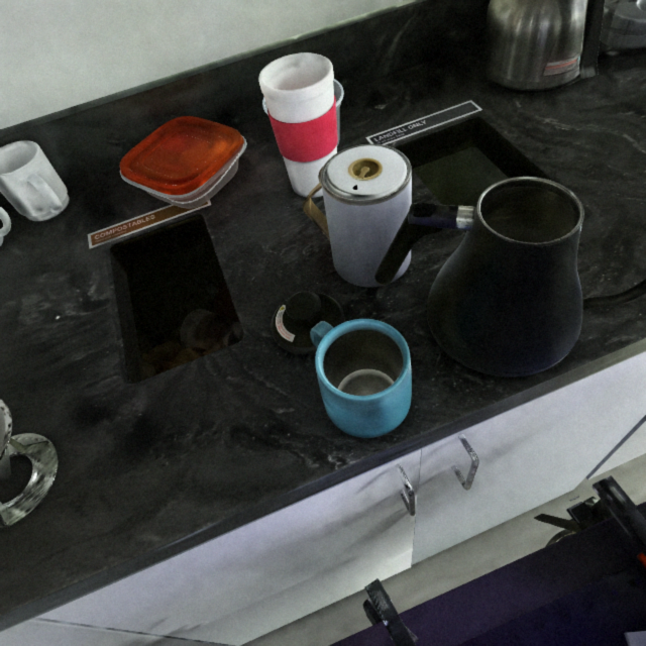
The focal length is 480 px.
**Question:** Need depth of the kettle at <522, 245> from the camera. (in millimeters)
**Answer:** 370 mm.

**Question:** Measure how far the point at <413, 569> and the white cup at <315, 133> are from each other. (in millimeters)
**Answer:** 1023 mm.

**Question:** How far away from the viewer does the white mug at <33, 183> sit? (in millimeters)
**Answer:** 656 mm.

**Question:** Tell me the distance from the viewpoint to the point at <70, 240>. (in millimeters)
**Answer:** 688 mm.

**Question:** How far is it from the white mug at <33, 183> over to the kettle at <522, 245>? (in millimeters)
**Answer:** 631 mm.

